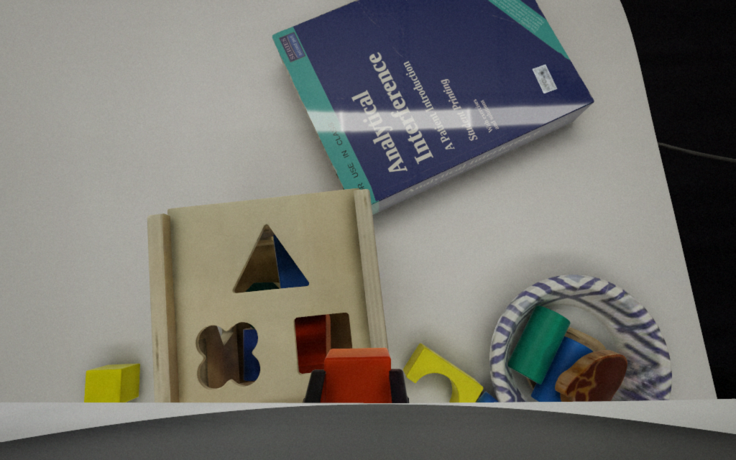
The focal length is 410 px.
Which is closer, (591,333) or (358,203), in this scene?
(358,203)

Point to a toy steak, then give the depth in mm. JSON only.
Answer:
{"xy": [604, 376], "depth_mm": 345}

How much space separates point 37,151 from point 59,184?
0.139 feet

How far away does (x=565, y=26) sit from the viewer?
1.416ft

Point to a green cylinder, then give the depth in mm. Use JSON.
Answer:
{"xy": [531, 343], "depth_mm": 349}

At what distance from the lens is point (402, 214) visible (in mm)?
401

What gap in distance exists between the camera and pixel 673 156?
1190 millimetres

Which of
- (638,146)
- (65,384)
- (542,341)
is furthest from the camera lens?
(638,146)

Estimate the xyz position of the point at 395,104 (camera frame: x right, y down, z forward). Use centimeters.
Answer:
(2.5, -11.3, 37.2)

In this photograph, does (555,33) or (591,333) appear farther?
(555,33)

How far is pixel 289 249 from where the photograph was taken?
0.871ft

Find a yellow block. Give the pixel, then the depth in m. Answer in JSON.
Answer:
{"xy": [429, 358], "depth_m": 0.352}

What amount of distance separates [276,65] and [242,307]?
27.4 cm

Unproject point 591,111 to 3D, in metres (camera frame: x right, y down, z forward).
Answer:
(0.226, -0.120, 0.417)

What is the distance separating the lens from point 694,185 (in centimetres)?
117.7

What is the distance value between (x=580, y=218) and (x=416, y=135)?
7.16 inches

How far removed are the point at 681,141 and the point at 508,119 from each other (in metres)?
1.15

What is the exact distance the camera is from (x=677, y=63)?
4.047ft

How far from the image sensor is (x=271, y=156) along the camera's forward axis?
410 mm

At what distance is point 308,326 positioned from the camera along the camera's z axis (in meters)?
0.33
